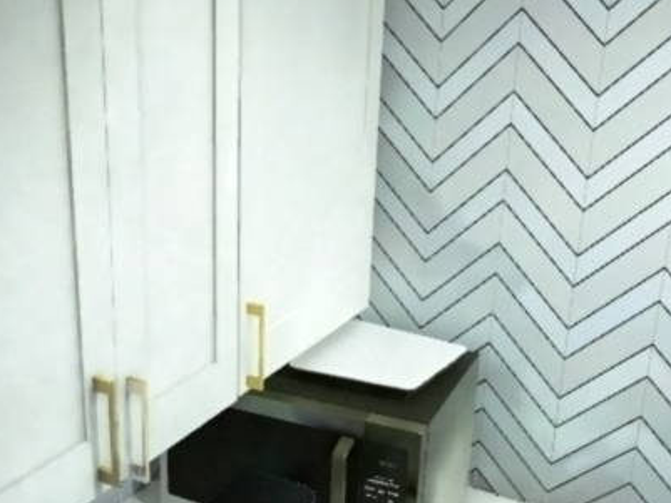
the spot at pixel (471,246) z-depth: 1.66m.
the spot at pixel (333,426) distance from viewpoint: 1.41m.
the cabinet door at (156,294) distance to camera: 1.09m.
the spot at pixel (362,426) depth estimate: 1.38m.
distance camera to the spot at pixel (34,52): 0.83m.
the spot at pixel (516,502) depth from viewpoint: 1.75m.
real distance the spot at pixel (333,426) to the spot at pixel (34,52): 0.83m.
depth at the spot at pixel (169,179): 1.08m.
